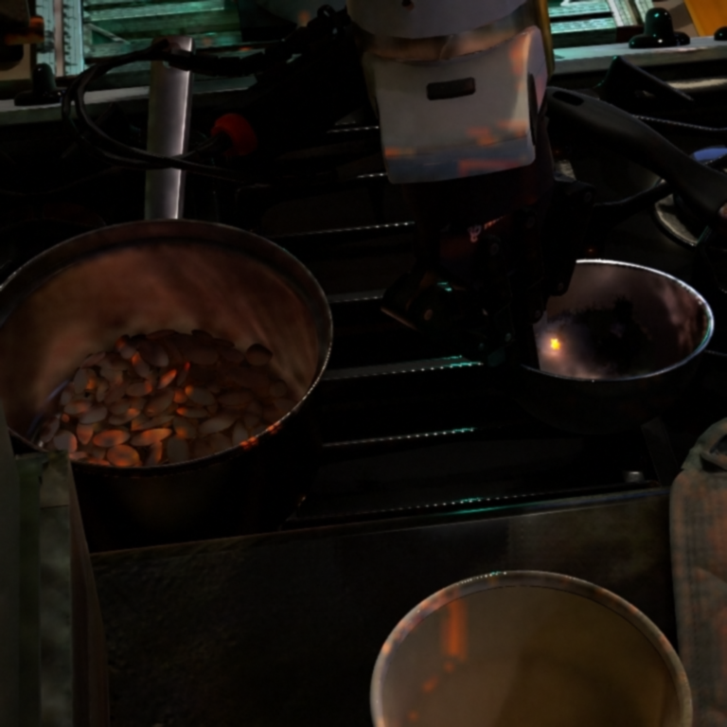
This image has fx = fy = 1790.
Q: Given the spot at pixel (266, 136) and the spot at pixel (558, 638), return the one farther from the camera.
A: the spot at pixel (266, 136)
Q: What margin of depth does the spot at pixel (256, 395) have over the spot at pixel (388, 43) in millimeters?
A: 201 mm
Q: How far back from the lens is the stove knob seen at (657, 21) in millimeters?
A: 1345 mm
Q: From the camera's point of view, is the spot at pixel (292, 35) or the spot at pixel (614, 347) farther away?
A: the spot at pixel (614, 347)
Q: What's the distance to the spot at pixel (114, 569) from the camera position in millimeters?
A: 761 mm
